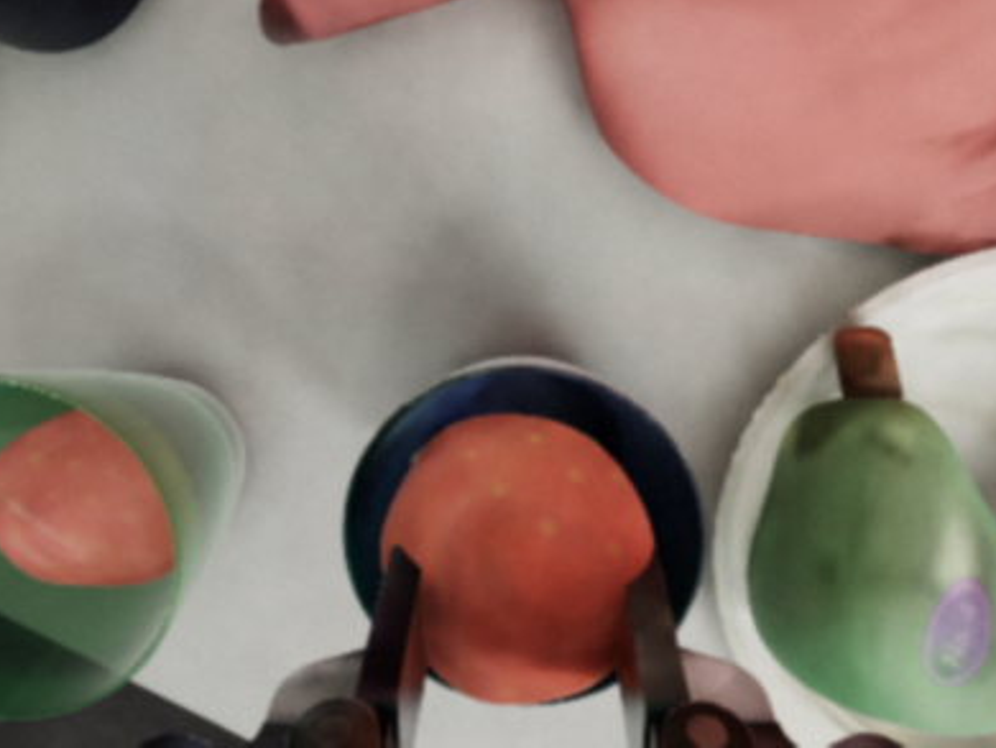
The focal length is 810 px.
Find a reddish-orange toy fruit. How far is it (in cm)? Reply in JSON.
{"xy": [545, 590], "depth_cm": 13.1}
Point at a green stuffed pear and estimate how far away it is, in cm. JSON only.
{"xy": [890, 537], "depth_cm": 18.5}
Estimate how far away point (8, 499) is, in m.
0.191
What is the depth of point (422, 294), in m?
0.246
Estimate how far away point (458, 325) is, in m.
0.247
